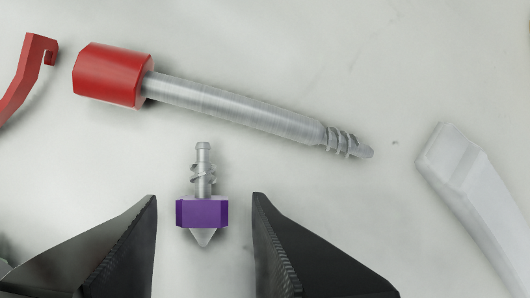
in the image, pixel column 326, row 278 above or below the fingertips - below
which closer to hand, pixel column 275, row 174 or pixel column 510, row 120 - pixel column 275, row 174
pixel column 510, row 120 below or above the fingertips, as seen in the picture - above
